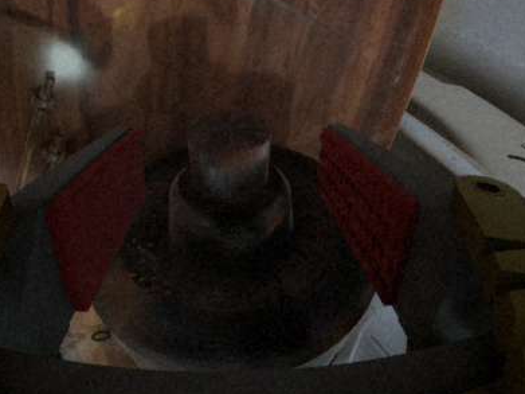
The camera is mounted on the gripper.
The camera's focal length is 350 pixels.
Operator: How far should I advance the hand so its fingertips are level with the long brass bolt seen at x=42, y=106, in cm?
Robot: About 3.2 centimeters.
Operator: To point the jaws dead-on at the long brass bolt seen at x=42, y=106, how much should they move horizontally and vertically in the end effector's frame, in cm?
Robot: Left: 8.0 centimeters, then up: 1.5 centimeters.
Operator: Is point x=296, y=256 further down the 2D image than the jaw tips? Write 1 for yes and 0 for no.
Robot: 1.
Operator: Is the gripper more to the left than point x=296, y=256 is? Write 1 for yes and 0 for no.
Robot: 1
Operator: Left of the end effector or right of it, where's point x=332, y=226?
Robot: Right.
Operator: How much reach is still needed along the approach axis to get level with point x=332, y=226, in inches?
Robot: About 0.7 inches.
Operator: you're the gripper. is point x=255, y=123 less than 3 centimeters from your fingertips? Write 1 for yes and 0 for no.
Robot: 1
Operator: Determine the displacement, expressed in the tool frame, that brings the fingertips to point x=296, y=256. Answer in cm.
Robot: Right: 2.5 centimeters, then down: 3.9 centimeters, then forward: 0.6 centimeters.
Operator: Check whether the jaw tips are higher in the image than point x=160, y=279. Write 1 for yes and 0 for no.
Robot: 1.
